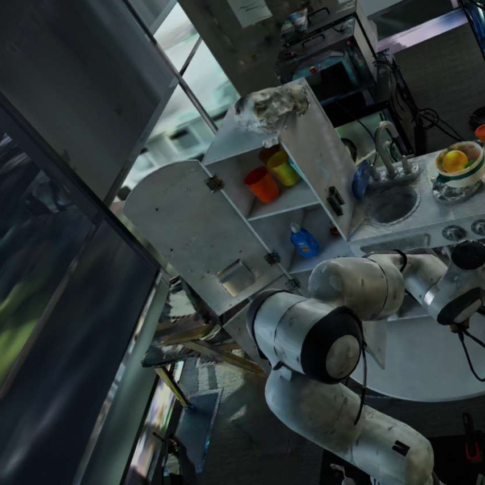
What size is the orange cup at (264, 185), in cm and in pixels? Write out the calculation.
Real span ≈ 10.5 cm
Opposite edges: (251, 171), (275, 197)
Span in the image = √((275 - 251)² + (197 - 171)²) = 35 px
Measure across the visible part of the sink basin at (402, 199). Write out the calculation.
Real span ≈ 16.7 cm
Opposite edges: (366, 220), (419, 190)
Span in the image = √((419 - 366)² + (220 - 190)²) = 61 px
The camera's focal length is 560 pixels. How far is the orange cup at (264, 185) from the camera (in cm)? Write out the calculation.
Distance = focal length · real span / span in the image = 560 · 10.5 / 35 = 168.0 cm
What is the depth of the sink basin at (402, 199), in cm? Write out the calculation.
Distance = focal length · real span / span in the image = 560 · 16.7 / 61 = 153.3 cm
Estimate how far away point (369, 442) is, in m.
1.017
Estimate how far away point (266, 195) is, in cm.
158.5
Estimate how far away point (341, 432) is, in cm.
93.7
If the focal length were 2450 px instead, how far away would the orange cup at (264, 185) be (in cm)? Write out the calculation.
Distance = focal length · real span / span in the image = 2450 · 10.5 / 35 = 735.0 cm
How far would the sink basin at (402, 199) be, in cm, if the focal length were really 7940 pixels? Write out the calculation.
Distance = focal length · real span / span in the image = 7940 · 16.7 / 61 = 2173.7 cm
